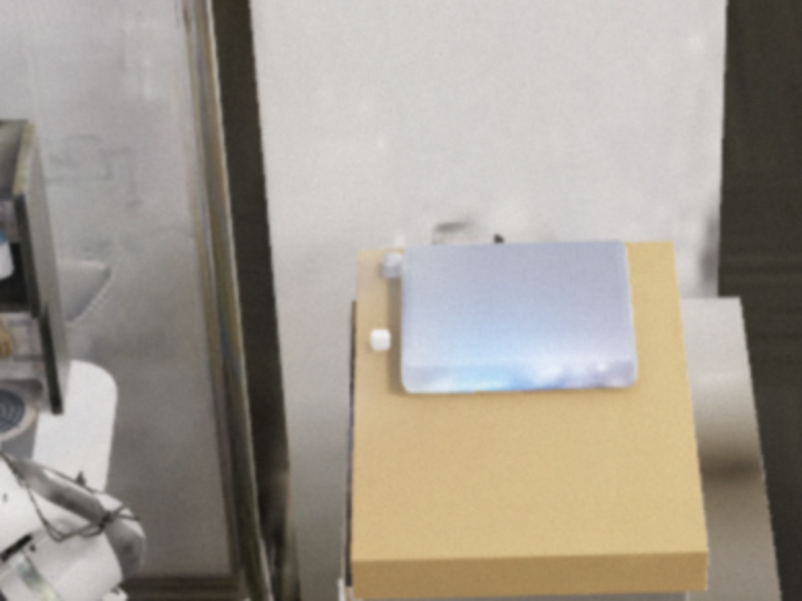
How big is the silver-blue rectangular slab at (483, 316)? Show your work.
Actual size ≈ 23.0 cm
Edges: (401, 319), (633, 313)
Size in pixels = √((633 − 401)² + (319 − 313)²) = 232 px
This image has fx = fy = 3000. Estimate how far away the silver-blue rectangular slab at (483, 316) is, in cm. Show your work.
Depth = focal length × actual size / size in pixels = 3000 × 23.0 / 232 = 297.4 cm
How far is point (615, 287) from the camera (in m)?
3.005
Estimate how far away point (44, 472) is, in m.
3.069
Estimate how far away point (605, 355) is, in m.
2.924
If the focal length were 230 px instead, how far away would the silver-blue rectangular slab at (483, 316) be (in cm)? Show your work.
Depth = focal length × actual size / size in pixels = 230 × 23.0 / 232 = 22.8 cm
